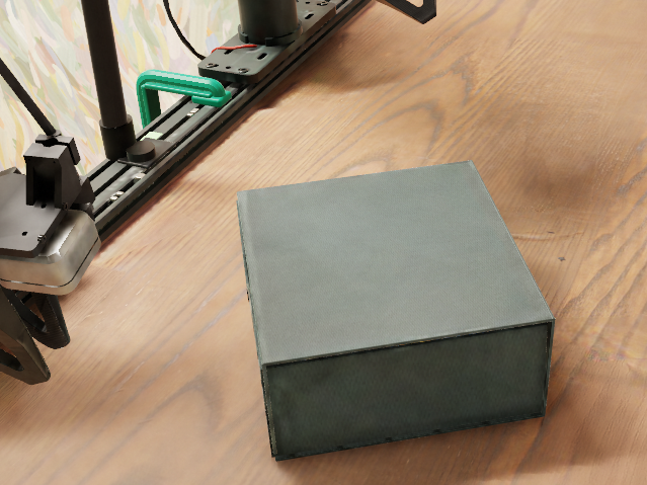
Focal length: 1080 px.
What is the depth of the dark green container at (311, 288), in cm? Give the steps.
Real size: about 18.4 cm
Edge pixels: (253, 327), (536, 284)
Size in the image = sqrt((536 - 253)^2 + (327 - 284)^2) = 286 px
Distance from the camera = focal length * real size / size in the image = 1080 * 18.4 / 286 = 69.5 cm
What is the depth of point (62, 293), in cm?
53.1
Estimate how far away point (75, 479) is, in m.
0.69
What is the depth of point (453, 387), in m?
0.69
